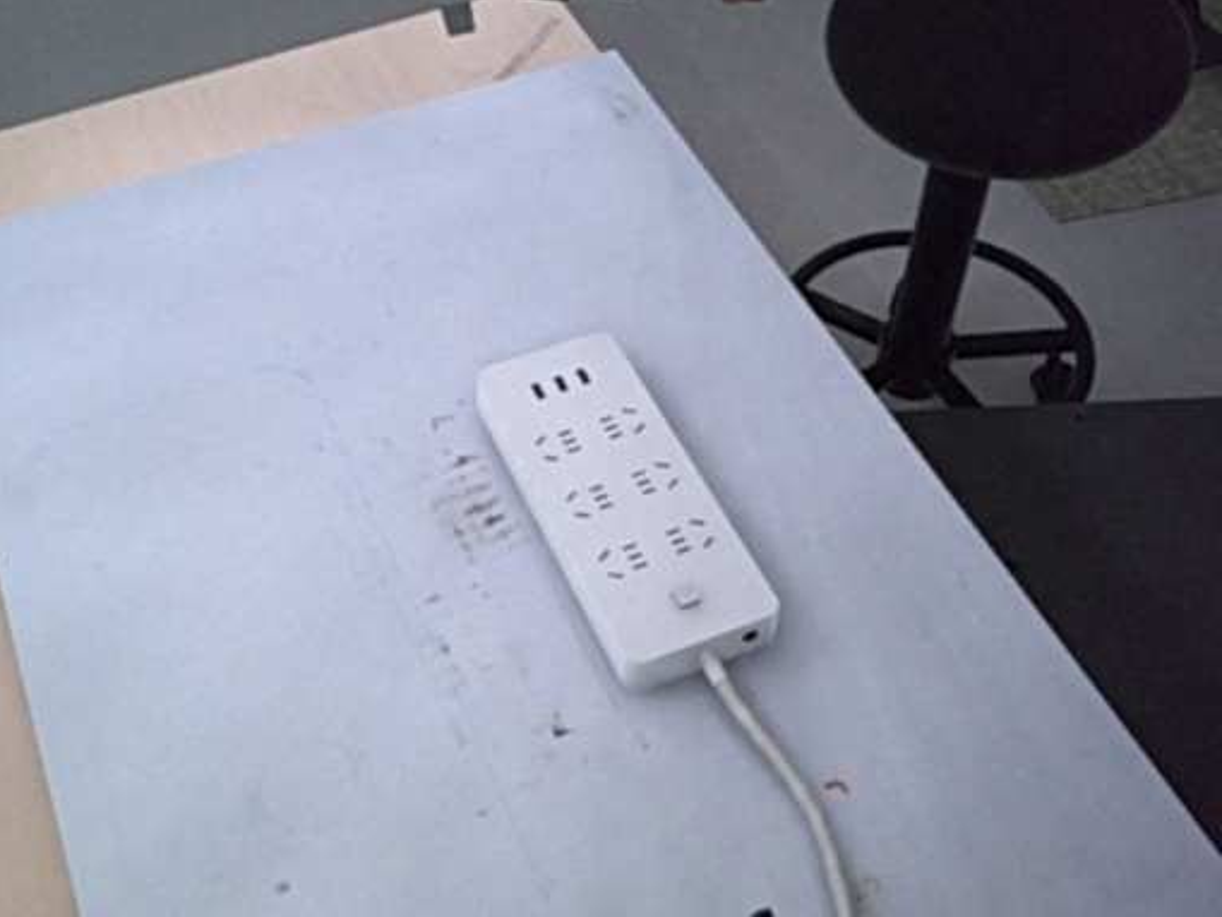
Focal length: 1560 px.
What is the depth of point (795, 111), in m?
2.09
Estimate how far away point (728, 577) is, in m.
0.80
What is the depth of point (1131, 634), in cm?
110.6
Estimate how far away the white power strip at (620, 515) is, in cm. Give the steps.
Actual size ≈ 8.9 cm
Edges: (553, 551), (698, 475)
Size in the image = √((698 - 553)² + (551 - 475)²) = 164 px
Distance = focal length × actual size / size in the image = 1560 × 8.9 / 164 = 84.7 cm
